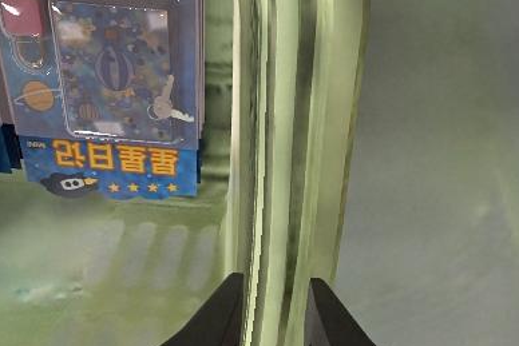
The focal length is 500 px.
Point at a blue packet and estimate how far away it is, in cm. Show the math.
Position in the image: (92, 110)
Edge pixels: (4, 79), (197, 79)
Apparent span = 197 − 4 = 193 px
Real span ≈ 9.8 cm
Distance = focal length × real span ÷ apparent span = 500 × 9.8 ÷ 193 = 25.4 cm
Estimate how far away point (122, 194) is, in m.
0.29
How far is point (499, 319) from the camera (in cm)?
38.0
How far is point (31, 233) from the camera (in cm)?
28.6
